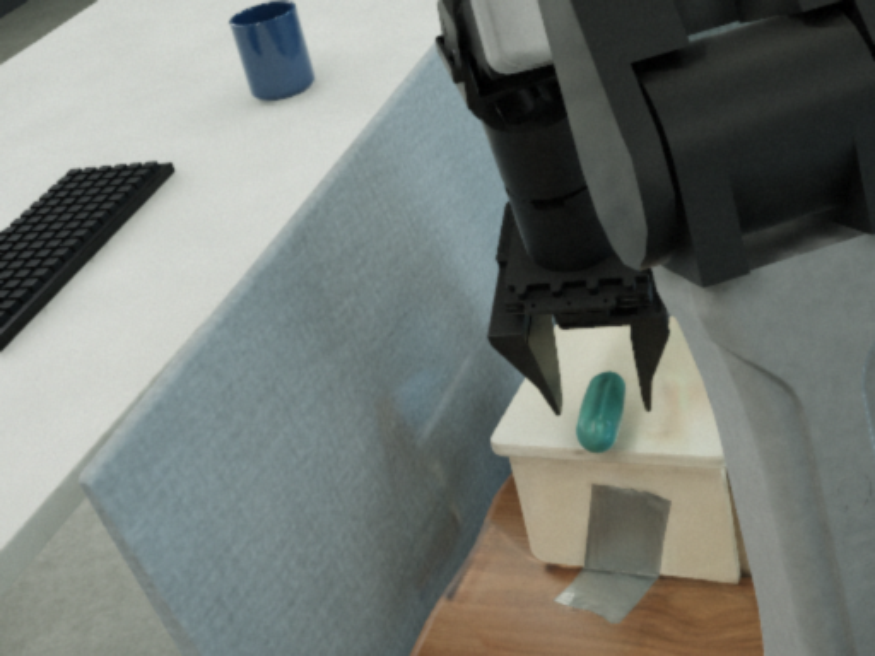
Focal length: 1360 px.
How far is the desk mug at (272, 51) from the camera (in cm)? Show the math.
Actual size ≈ 7.7 cm
Edges: (241, 60), (305, 42)
Apparent size = √((305 − 241)² + (60 − 42)²) = 66 px
Depth = focal length × actual size ÷ apparent size = 1360 × 7.7 ÷ 66 = 158.7 cm
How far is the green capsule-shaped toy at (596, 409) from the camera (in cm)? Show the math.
Actual size ≈ 2.5 cm
Edges: (581, 406), (623, 417)
Apparent size = √((623 − 581)² + (417 − 406)²) = 43 px
Depth = focal length × actual size ÷ apparent size = 1360 × 2.5 ÷ 43 = 79.1 cm
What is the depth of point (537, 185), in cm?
69.4
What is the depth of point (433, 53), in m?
1.107
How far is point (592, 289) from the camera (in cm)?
72.9
